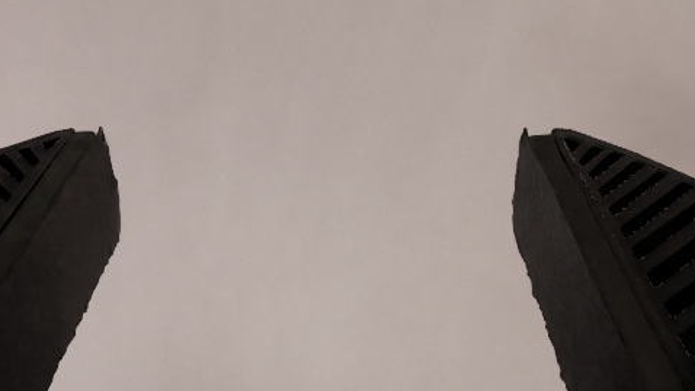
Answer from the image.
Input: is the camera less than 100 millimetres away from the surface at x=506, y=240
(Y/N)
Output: N.
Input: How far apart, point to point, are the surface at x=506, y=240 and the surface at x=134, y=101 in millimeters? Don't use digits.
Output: One hundred thirty-nine millimetres.
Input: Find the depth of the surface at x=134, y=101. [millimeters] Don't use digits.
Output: Two hundred thirty-five millimetres.
